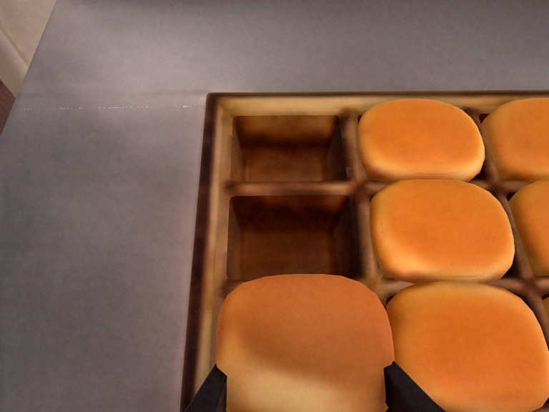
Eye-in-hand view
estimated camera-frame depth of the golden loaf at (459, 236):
5.9 inches
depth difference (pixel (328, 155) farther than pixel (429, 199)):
2.4 inches
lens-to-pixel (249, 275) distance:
7.5 inches
